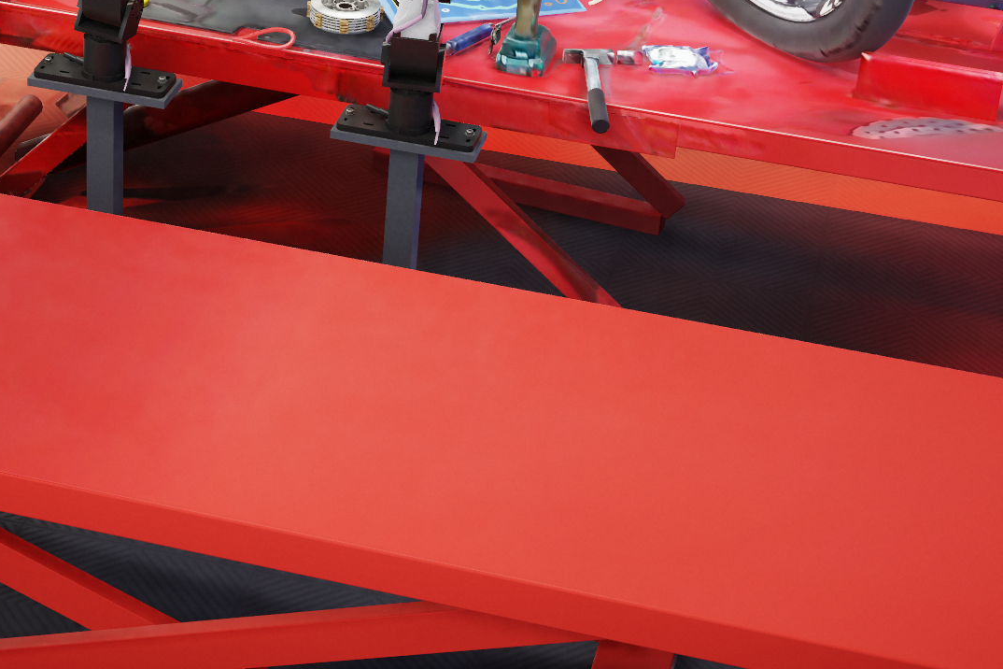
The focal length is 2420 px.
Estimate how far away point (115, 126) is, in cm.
354.3
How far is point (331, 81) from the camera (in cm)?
366.6
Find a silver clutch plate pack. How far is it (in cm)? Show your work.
Location: (347, 5)
Endpoints: (307, 11), (382, 11)
Size in pixels = 382 - 307 = 75 px
True size ≈ 11.7 cm
Depth = focal length × true size / size in pixels = 2420 × 11.7 / 75 = 377.5 cm
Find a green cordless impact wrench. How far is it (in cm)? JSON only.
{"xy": [521, 50], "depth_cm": 362.7}
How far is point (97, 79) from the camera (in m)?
3.493
